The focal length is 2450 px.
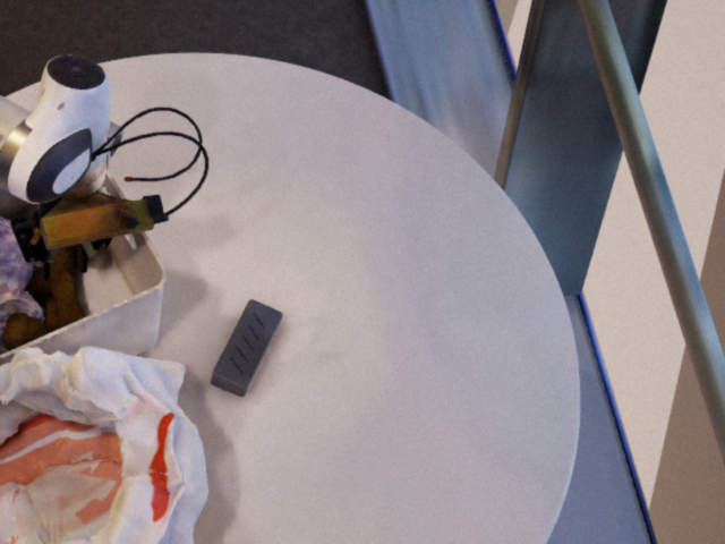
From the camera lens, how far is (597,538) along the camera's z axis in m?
3.899

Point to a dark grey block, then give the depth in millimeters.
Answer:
[255,339], 3177 millimeters

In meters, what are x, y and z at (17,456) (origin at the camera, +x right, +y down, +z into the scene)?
(-0.435, 0.232, 3.083)

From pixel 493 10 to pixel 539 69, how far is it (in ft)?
3.077

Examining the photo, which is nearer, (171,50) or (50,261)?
(50,261)

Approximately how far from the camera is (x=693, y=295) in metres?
3.078

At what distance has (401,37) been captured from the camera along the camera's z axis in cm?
436.6

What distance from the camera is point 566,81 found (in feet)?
11.629

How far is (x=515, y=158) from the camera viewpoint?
12.141 feet

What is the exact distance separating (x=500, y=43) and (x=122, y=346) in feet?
4.746

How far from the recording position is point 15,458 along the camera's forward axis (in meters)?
3.081

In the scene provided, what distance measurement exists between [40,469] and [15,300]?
0.713ft

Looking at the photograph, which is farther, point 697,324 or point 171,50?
point 171,50

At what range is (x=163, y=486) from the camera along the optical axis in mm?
2921

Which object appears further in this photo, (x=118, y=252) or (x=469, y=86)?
(x=469, y=86)

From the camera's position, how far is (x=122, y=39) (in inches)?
171.02

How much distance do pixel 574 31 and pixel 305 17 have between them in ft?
3.435

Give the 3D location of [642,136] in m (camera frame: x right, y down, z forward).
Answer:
(0.366, -0.177, 3.194)
